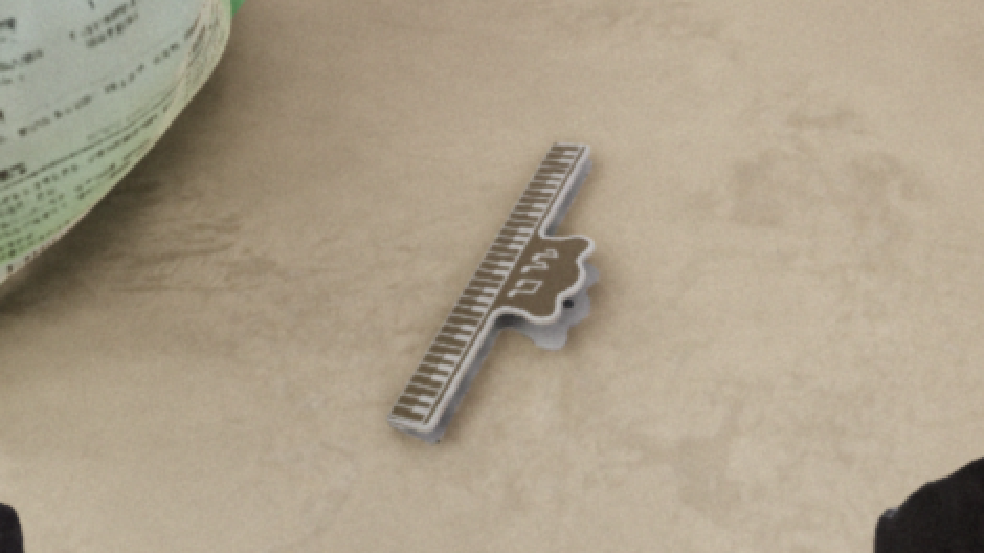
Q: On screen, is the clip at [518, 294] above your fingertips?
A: Yes.
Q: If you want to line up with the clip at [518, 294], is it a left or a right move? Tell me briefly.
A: Should be right.
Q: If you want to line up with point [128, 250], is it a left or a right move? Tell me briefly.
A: Should be left.
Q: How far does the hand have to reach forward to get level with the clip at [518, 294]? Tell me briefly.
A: Around 9.9 in forward.
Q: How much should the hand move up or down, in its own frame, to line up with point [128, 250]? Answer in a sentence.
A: For the arm to point straight at point [128, 250], its up/down shift in the gripper frame is 2.8 in down.
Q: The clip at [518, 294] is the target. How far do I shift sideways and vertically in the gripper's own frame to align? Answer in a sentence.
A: It's 0.5 in right and 3.0 in down in the gripper's frame.
